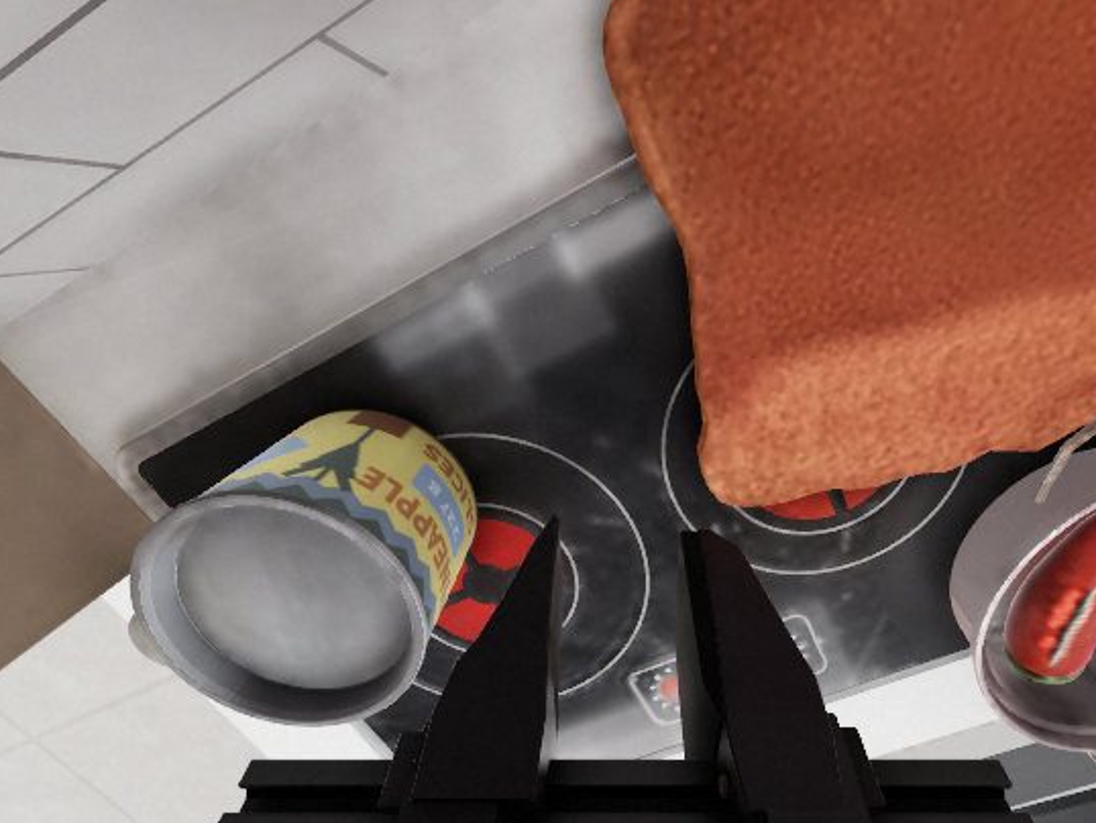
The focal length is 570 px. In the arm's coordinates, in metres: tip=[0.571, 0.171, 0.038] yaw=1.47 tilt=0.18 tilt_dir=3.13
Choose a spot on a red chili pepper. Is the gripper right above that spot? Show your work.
Red chili pepper: at (1088, 591)
Where the gripper would land: (622, 449)
Offset right in the picture ≈ 0.121 m
Offset up in the picture ≈ -0.025 m
Picture right, in the arm's axes = (cos(yaw), sin(yaw)) = (cos(1.47), sin(1.47)) = (0.101, 0.995)
Picture up, in the arm's axes = (-sin(yaw), cos(yaw)) = (-0.995, 0.101)
Move = offset right × picture right + offset up × picture up = 0.121 × (0.101, 0.995) + (-0.025) × (-0.995, 0.101) = (0.037, 0.118) m
Goal = tip + move = (0.571, 0.171) + (0.037, 0.118) = (0.608, 0.289) m
Length of the move = √(0.037² + 0.118²) = 0.124 m
Lined up (within 0.02 m)? 0.124 ≥ 0.02, so no
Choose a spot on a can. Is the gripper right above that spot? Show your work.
Can: at (351, 622)
Where the gripper would land: (622, 449)
Offset right in the picture ≈ -0.065 m
Offset up in the picture ≈ -0.026 m
Picture right, in the arm's axes = (cos(yaw), sin(yaw)) = (cos(1.47), sin(1.47)) = (0.101, 0.995)
Picture up, in the arm's axes = (-sin(yaw), cos(yaw)) = (-0.995, 0.101)
Move = offset right × picture right + offset up × picture up = -0.065 × (0.101, 0.995) + (-0.026) × (-0.995, 0.101) = (0.019, -0.067) m
Goal = tip + move = (0.571, 0.171) + (0.019, -0.067) = (0.590, 0.104) m
Length of the move = √(0.019² + (-0.067)²) = 0.070 m
Lined up (within 0.02 m)? 0.070 ≥ 0.02, so no
